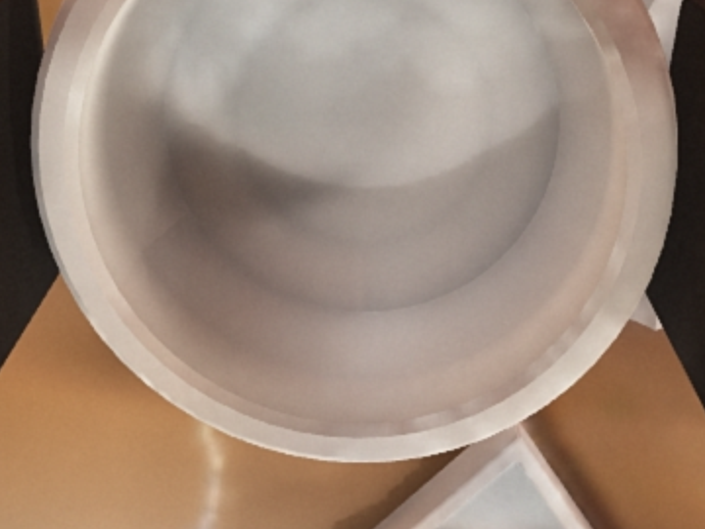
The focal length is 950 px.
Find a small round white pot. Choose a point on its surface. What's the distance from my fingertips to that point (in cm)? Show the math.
Where the fingertips would meet: at (357, 133), depth ≈ 9.2 cm
Small round white pot: at (316, 57), depth ≈ 10.4 cm
Ahead = object depth - fingertip depth = 10.4 - 9.2 = 1.2 cm
Right of the fingertips ≈ -0.4 cm
Down from the fingertips ≈ -1.0 cm
Straight-line distance = √(ahead² + right² + down²) = √(1.2² + (-0.4)² + (-1.0)²) = 1.6 cm
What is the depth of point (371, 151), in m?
0.107
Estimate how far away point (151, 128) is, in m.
0.100
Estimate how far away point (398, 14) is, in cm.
10.2
